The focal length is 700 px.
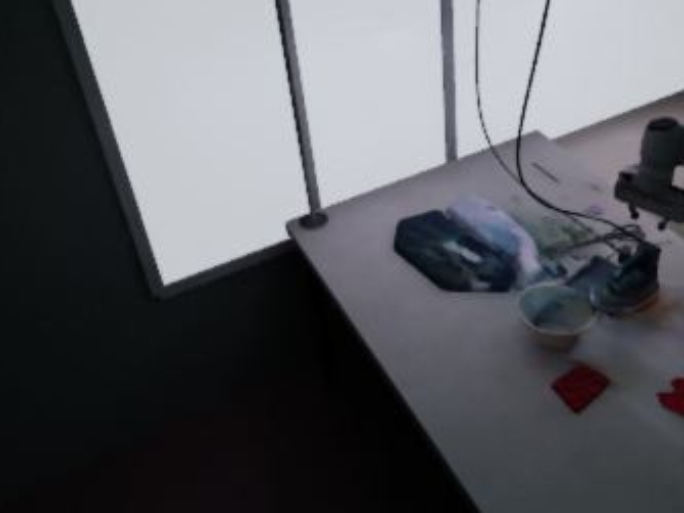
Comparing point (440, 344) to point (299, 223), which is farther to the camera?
point (299, 223)

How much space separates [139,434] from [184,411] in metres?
0.174

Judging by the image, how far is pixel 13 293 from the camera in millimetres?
2222

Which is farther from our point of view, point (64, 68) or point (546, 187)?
point (546, 187)

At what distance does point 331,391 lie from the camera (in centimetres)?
280.4

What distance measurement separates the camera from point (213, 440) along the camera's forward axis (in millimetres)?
2685

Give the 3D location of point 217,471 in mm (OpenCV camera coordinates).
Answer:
(-433, 755, 2570)

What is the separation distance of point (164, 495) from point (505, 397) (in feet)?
4.511

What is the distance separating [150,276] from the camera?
2387 mm

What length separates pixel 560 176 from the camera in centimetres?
249.1

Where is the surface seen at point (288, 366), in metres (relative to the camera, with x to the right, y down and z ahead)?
(-0.209, 0.445, 2.907)

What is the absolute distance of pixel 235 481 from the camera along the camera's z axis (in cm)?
252.5

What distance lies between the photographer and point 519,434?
1.613 m

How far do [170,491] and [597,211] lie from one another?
1.741 meters

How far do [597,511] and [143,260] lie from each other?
1563 mm

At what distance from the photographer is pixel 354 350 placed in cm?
297.2

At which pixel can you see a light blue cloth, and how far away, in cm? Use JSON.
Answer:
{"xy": [482, 225], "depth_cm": 224.8}

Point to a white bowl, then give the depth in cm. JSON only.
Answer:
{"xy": [560, 319], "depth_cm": 186.9}
